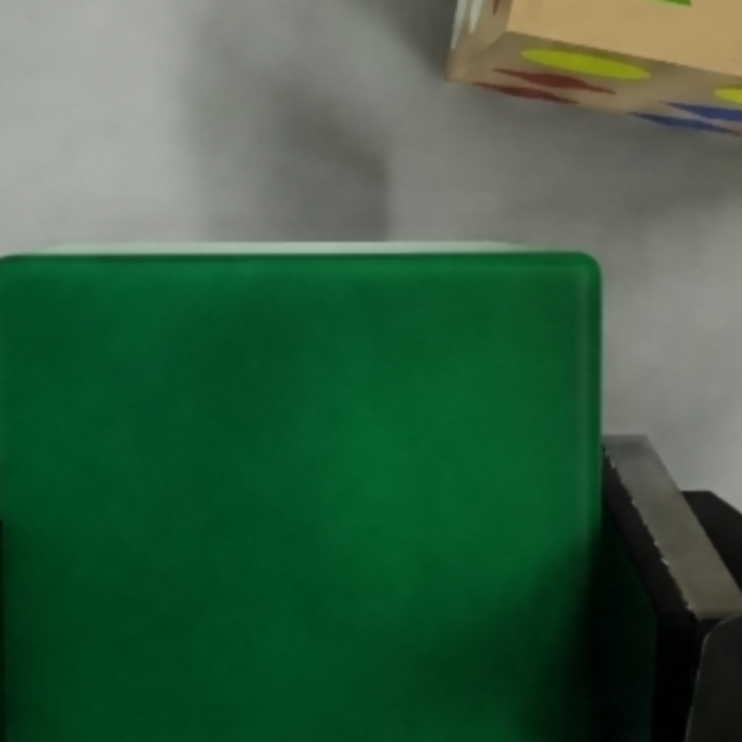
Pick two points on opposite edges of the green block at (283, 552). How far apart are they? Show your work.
Physical span ≈ 4.8 cm
Edge pixels: (2, 552), (600, 552)
Span in pixels = 600 - 2 = 598 px
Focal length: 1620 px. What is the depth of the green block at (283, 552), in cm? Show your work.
Distance from the camera = focal length × physical span / span in pixels = 1620 × 4.8 / 598 = 13.0 cm
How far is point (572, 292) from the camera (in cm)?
12.9
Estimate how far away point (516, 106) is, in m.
0.191
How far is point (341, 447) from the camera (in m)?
0.129
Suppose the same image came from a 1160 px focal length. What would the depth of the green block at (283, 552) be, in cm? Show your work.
Distance from the camera = focal length × physical span / span in pixels = 1160 × 4.8 / 598 = 9.3 cm
